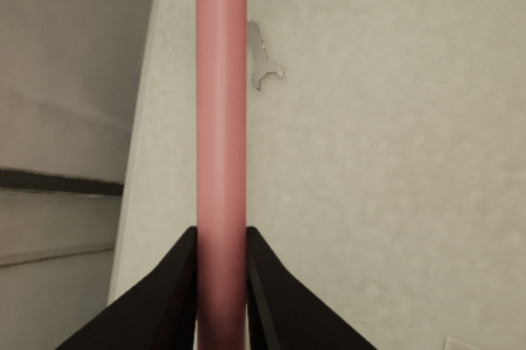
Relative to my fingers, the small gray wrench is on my right.
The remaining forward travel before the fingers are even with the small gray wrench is 17.7 cm.
